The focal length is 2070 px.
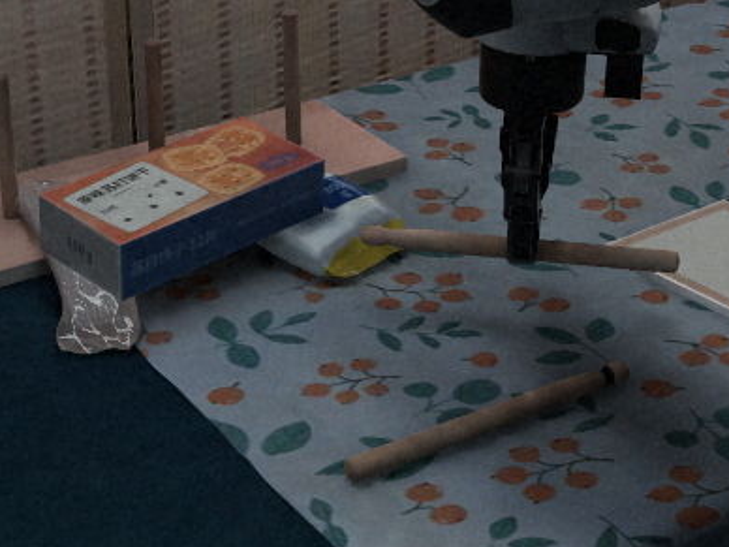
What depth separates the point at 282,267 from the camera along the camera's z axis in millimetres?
1625

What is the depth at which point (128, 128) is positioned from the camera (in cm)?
199.4

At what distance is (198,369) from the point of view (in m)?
1.489

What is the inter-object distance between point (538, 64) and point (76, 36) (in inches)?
24.93

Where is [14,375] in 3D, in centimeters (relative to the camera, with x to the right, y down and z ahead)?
(-25.0, 7.2, 148.5)

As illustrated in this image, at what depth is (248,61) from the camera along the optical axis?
6.769ft

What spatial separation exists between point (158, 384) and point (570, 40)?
37.8 cm

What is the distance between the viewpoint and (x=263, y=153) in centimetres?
161.5

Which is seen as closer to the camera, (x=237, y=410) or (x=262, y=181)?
(x=237, y=410)

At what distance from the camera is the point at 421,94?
1928mm

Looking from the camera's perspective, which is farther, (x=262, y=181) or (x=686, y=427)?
(x=262, y=181)

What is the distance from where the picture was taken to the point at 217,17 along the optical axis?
2018 millimetres

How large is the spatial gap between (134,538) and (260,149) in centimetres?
41.4

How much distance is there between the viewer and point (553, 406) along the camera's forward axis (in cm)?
143.2

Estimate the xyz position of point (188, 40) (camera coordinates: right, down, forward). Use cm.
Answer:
(-17.0, -22.6, 200.6)

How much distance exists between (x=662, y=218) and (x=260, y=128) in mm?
340
